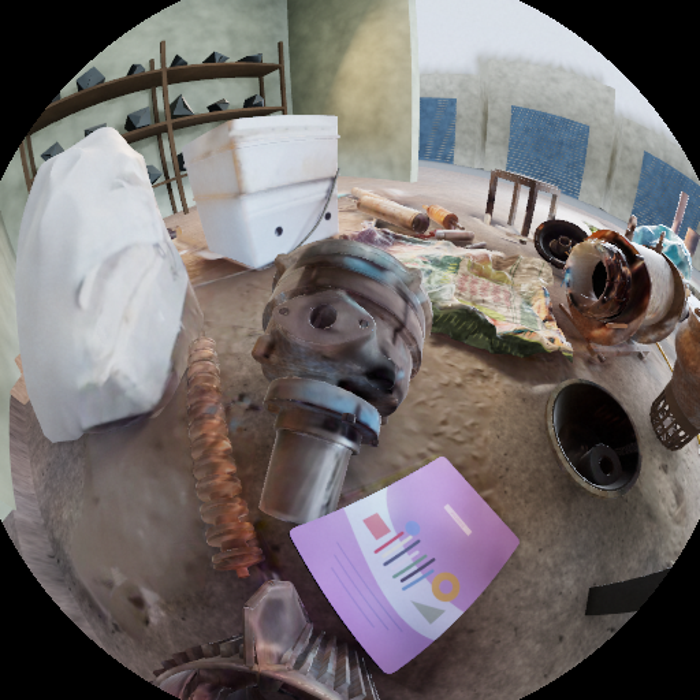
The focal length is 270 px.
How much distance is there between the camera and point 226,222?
77.8 cm

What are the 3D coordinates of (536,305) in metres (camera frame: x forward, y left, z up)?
(0.604, -0.511, 0.122)

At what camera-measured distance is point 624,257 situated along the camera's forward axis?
337mm

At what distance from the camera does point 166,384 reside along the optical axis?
42.0 centimetres

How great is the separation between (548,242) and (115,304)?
1339 millimetres

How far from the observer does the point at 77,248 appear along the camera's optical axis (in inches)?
8.12

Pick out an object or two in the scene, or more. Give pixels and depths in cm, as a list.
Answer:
- purple book [364, 550]: 20.4 cm
- white plastic box [293, 178]: 72.7 cm
- white sack [90, 349]: 30.4 cm

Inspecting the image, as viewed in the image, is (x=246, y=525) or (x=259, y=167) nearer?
(x=246, y=525)

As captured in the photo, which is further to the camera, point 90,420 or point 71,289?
point 90,420

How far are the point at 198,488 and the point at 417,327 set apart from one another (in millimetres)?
346

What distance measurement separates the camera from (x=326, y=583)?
0.552 ft

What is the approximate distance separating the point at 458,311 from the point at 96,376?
711 mm

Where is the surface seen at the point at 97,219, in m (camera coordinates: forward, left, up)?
(0.226, 0.359, 0.186)

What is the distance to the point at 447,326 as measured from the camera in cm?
52.5

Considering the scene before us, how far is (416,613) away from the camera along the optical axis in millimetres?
153

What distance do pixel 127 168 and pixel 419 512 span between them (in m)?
0.708

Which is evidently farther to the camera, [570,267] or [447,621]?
[570,267]

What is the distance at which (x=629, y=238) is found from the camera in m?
0.328
